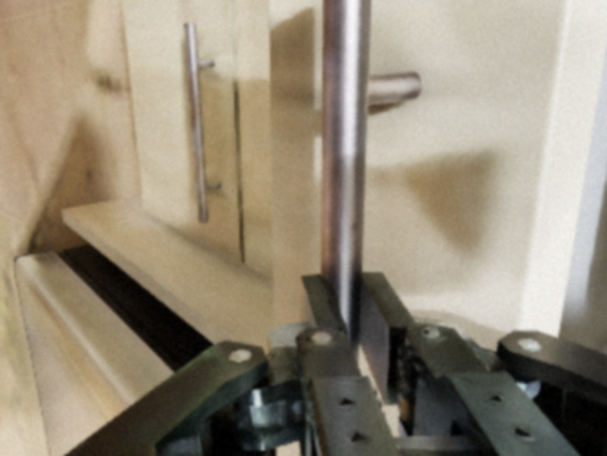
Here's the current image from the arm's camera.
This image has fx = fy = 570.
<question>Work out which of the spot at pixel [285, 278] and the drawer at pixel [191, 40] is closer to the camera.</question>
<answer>the spot at pixel [285, 278]</answer>
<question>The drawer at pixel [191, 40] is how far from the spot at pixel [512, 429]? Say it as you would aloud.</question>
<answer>five hundred thirty millimetres</answer>
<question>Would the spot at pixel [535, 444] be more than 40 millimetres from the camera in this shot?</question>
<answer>yes</answer>
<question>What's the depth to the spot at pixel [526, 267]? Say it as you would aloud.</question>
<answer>one hundred fifty millimetres</answer>
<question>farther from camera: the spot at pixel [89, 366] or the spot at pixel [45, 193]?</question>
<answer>the spot at pixel [45, 193]</answer>
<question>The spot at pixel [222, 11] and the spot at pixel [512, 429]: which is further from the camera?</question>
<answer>the spot at pixel [222, 11]</answer>
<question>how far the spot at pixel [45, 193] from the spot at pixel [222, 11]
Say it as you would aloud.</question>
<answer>four hundred fifty-eight millimetres</answer>
